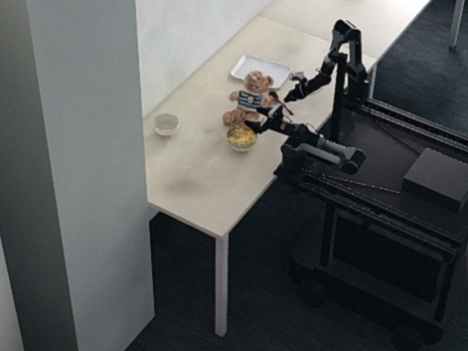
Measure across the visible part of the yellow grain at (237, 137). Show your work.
True span ≈ 12.3 cm
Edges: (227, 137), (255, 137)
Apparent span = 255 - 227 = 28 px
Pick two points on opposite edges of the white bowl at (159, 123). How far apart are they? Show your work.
True span ≈ 11.5 cm
Edges: (153, 124), (178, 124)
Apparent span = 178 - 153 = 25 px
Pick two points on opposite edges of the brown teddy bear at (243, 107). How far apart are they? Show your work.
True span ≈ 29.5 cm
Edges: (228, 126), (270, 76)
Apparent span = √((270 - 228)² + (126 - 76)²) = 65 px
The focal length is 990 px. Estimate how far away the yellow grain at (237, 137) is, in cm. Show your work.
Depth = focal length · true span / apparent span = 990 · 12.3 / 28 = 434.9 cm
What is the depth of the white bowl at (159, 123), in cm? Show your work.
Depth = focal length · true span / apparent span = 990 · 11.5 / 25 = 455.4 cm
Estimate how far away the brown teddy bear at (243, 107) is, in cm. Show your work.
Depth = focal length · true span / apparent span = 990 · 29.5 / 65 = 449.3 cm
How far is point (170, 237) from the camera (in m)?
5.003
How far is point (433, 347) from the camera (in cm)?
449.7
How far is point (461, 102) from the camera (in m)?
5.791
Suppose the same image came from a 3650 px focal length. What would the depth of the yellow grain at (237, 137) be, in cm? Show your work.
Depth = focal length · true span / apparent span = 3650 · 12.3 / 28 = 1603.4 cm
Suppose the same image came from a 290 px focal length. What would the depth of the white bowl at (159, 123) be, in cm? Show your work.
Depth = focal length · true span / apparent span = 290 · 11.5 / 25 = 133.4 cm
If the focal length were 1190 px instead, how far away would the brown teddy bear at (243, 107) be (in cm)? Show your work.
Depth = focal length · true span / apparent span = 1190 · 29.5 / 65 = 540.1 cm
